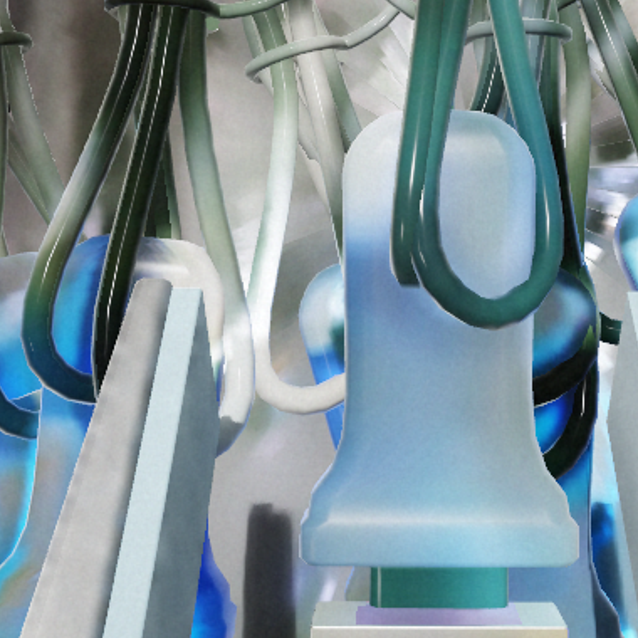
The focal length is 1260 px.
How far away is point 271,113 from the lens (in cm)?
20.6

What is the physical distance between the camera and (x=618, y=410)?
0.134 meters

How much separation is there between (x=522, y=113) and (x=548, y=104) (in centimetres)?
1.6

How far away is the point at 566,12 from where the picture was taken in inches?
7.09

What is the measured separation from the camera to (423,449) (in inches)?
5.92

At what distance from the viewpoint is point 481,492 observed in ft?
0.492

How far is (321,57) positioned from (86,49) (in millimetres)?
46

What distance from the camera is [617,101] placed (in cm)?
18.0

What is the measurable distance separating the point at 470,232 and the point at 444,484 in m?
0.030

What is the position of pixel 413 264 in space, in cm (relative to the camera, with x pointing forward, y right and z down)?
(14.2, 1.1, -0.6)

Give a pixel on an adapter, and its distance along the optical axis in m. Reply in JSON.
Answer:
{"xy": [452, 254], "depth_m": 0.150}

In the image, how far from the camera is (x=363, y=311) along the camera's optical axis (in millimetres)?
151

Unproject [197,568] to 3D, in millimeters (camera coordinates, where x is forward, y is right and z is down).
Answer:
(129, -12, 25)

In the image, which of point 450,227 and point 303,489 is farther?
point 303,489

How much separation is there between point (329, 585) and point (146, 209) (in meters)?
0.075

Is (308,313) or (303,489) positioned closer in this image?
(308,313)

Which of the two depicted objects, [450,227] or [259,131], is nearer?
[450,227]

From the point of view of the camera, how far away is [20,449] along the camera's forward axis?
0.608ft
